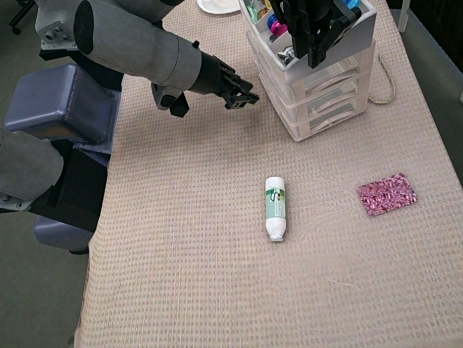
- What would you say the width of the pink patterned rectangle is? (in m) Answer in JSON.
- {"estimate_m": 0.06}
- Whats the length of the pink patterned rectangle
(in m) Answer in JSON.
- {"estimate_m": 0.09}
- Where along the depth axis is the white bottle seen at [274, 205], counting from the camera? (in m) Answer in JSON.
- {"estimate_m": 0.55}
